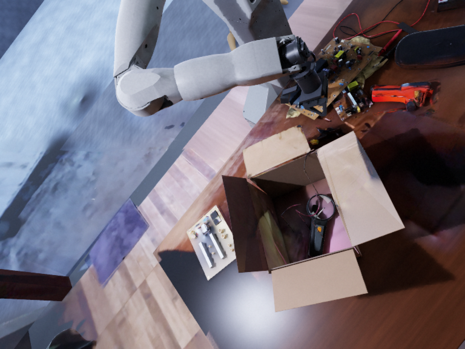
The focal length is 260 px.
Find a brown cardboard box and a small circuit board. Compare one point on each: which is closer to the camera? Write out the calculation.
Brown cardboard box: pixel (338, 165), depth: about 64.2 cm
Small circuit board: pixel (356, 101), depth: about 87.8 cm
Depths: 64.2 < 87.8
Closer: brown cardboard box
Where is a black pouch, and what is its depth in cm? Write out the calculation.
Position in the image: (440, 43)
Edge pixels: (429, 69), (430, 29)
Size in the image = sqrt((430 - 429)^2 + (69 - 29)^2) = 40 px
True size: about 13.1 cm
Depth = focal length * true size / size in the image = 260 * 13.1 / 40 = 85.2 cm
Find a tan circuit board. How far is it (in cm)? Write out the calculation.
Position in the image: (211, 249)
Edge pixels: (202, 216), (224, 267)
Size in the image = sqrt((224 - 202)^2 + (267 - 216)^2) = 56 px
True size: about 22.1 cm
Depth = focal length * true size / size in the image = 260 * 22.1 / 56 = 102.6 cm
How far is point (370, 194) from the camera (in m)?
0.574
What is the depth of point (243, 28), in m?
1.045
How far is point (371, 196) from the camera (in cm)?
57.2
